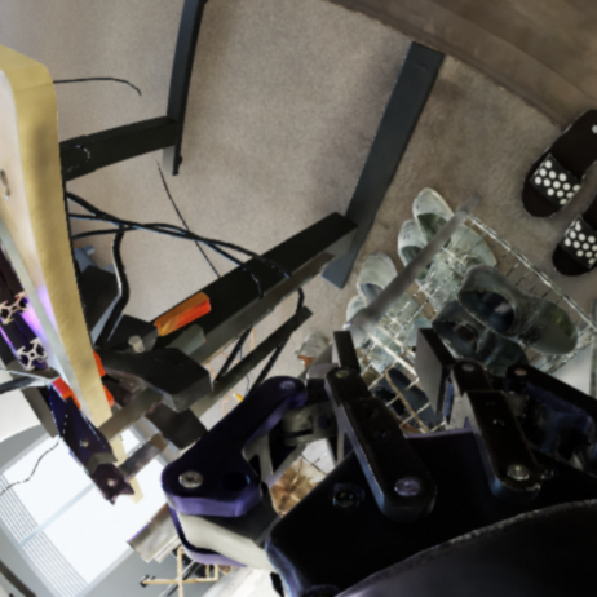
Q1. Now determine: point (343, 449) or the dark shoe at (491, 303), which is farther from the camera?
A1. It's the dark shoe at (491, 303).

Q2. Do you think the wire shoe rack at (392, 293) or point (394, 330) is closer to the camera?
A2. The wire shoe rack at (392, 293) is the nearer one.

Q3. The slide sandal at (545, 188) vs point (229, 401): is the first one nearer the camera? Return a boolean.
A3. true

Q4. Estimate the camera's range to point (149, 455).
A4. Maybe 34.2 centimetres.

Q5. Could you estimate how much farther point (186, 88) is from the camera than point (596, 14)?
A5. It's 66.3 centimetres deeper.

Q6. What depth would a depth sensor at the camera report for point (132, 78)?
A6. Estimated at 130.1 centimetres.

